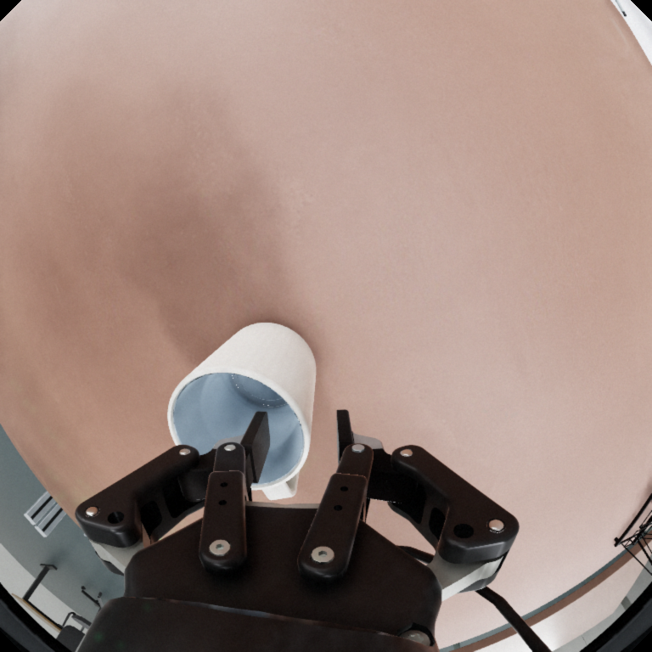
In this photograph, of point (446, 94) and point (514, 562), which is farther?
point (514, 562)

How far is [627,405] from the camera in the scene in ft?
0.860

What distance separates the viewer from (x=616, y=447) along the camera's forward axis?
0.917 feet

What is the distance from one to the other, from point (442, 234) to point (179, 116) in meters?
0.244

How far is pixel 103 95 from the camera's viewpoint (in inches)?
7.43

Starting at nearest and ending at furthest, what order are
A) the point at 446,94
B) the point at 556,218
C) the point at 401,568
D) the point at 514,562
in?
the point at 401,568 < the point at 446,94 < the point at 556,218 < the point at 514,562

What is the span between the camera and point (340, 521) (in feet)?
0.230

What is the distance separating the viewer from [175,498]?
105 mm

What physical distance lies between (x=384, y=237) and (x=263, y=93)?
15.6 centimetres

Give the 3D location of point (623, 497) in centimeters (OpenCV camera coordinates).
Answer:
(55.4, 31.9, 31.2)

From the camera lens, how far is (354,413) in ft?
0.858

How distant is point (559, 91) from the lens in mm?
179

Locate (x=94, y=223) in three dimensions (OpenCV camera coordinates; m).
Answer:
(-0.219, -0.097, 0.223)

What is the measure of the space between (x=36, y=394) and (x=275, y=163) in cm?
41.4

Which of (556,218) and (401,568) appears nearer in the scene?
(401,568)

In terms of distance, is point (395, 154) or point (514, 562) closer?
point (395, 154)

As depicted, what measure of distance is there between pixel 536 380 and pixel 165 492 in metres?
0.313

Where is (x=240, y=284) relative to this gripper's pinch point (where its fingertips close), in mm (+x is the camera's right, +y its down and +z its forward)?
(-55, -87, 75)

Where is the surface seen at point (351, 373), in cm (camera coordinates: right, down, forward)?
(2.1, 4.0, 25.2)

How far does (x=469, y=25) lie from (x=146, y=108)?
314 mm

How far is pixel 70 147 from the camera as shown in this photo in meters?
0.201

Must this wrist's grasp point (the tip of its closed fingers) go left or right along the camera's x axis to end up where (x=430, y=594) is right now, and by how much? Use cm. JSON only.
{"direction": "right", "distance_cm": 3.7}

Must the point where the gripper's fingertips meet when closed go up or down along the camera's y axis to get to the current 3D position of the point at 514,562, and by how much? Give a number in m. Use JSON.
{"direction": "down", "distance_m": 0.340}

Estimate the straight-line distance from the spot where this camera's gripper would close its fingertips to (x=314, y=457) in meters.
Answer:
0.133

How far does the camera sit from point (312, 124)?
204 mm

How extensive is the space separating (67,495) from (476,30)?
0.808 meters

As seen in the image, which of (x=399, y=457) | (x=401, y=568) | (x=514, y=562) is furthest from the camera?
(x=514, y=562)
